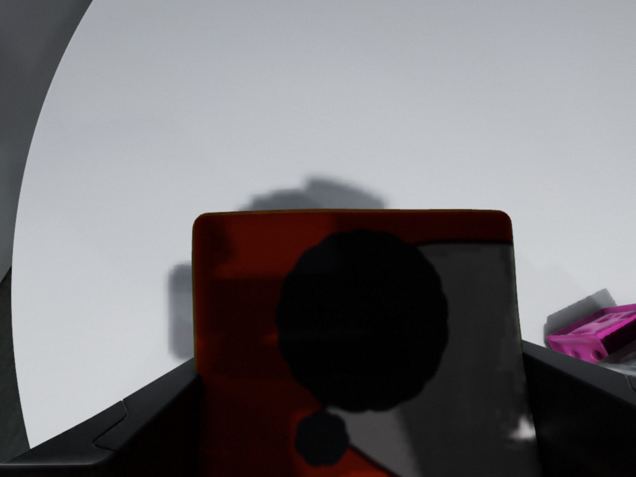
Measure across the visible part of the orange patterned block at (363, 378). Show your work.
Actual span ≈ 7.2 cm
Endpoints: (200, 391), (523, 366)
Span in the image = √((523 - 200)² + (391 - 366)²) = 324 px
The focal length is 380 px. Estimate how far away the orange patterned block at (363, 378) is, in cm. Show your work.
Depth = focal length · actual span / span in the image = 380 · 7.2 / 324 = 8.4 cm
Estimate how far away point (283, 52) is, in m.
0.332
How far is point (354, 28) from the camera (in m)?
0.336
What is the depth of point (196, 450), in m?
0.082
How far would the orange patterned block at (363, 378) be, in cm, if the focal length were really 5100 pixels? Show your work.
Depth = focal length · actual span / span in the image = 5100 · 7.2 / 324 = 113.3 cm
